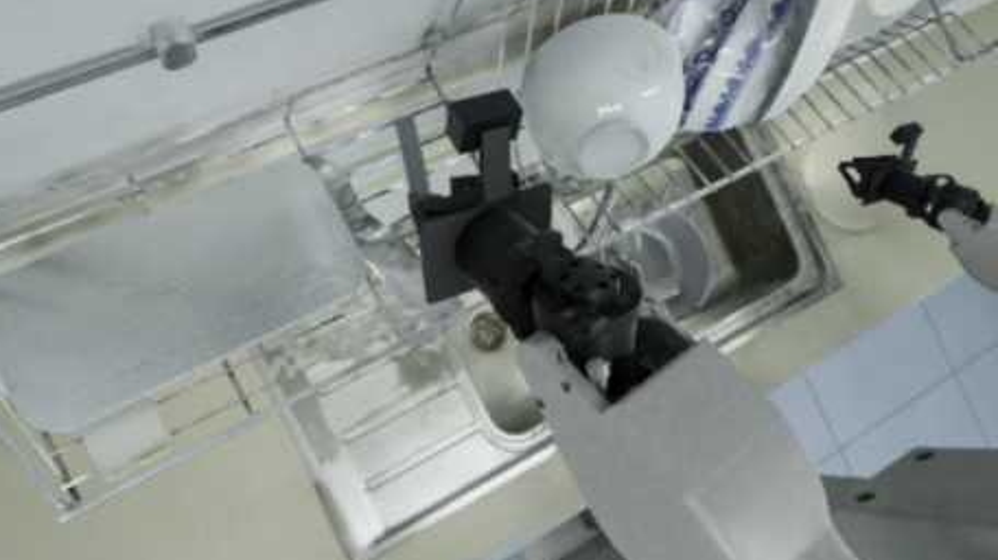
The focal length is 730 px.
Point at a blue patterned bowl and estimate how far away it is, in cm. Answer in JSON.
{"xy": [760, 49], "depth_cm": 59.2}
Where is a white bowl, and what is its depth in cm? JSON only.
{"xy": [633, 79], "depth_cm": 56.0}
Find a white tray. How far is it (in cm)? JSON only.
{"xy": [296, 254], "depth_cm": 56.1}
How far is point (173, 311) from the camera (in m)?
0.531
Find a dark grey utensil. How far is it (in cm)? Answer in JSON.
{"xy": [408, 136], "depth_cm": 63.1}
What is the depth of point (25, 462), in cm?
46.6
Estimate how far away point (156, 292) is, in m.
0.531
